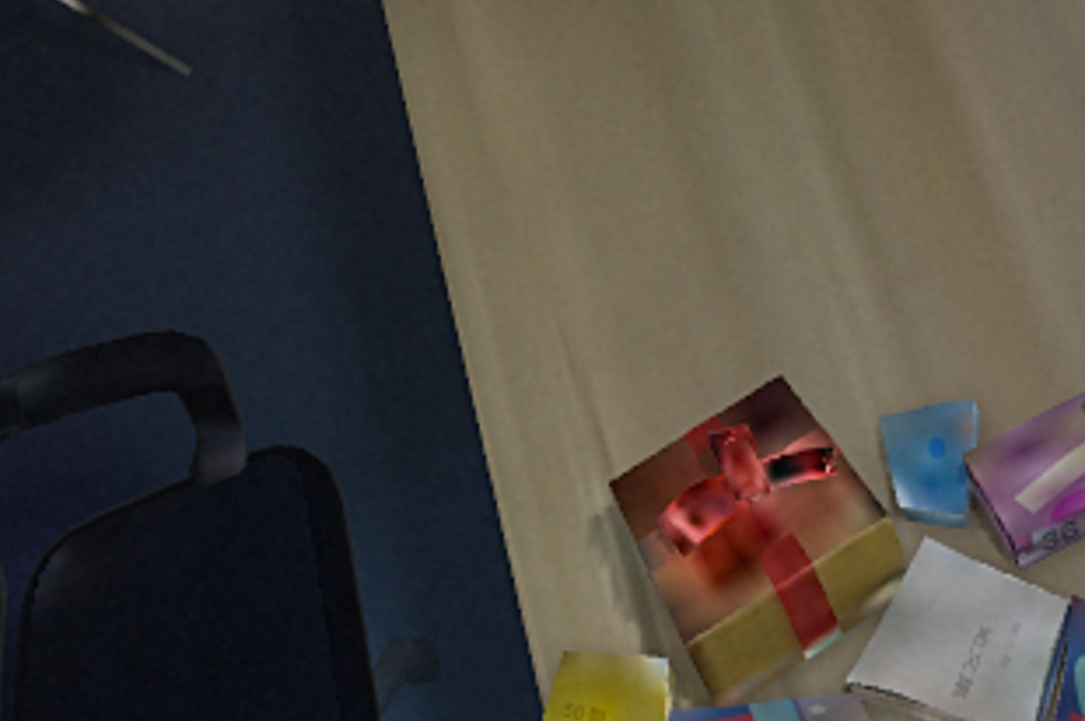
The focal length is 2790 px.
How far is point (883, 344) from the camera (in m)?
2.679
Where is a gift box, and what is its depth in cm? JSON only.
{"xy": [764, 589], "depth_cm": 244.0}
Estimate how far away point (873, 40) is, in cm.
285.7
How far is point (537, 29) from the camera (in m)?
3.015
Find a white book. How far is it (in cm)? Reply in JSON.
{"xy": [925, 649], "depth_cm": 246.2}
